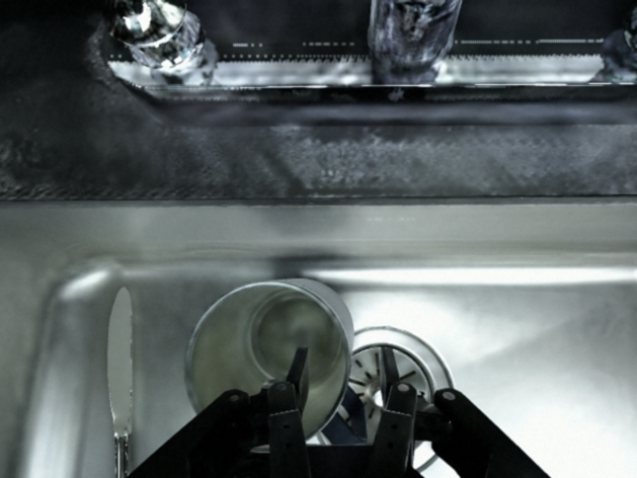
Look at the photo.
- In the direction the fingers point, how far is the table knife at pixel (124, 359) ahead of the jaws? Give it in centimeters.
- 7.0 centimeters ahead.
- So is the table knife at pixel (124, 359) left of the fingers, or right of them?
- Left, that's it.
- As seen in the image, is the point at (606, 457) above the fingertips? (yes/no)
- No.
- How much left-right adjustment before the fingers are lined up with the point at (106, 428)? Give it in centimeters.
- Something like 19.4 centimeters left.
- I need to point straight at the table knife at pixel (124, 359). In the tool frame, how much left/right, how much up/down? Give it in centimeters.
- The gripper should go 18.5 centimeters left and 3.7 centimeters down.
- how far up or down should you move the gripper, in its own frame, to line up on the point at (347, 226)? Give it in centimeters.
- In the tool frame, the vertical correction needed to align with the point at (347, 226) is 7.8 centimeters up.
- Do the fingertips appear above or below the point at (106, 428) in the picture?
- The fingertips appear above the point at (106, 428) in the picture.
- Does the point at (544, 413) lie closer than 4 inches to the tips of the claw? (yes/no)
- No.
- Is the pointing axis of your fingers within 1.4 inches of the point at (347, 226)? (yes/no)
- No.
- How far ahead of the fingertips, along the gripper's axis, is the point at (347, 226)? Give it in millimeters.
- 26 millimeters along the approach axis.
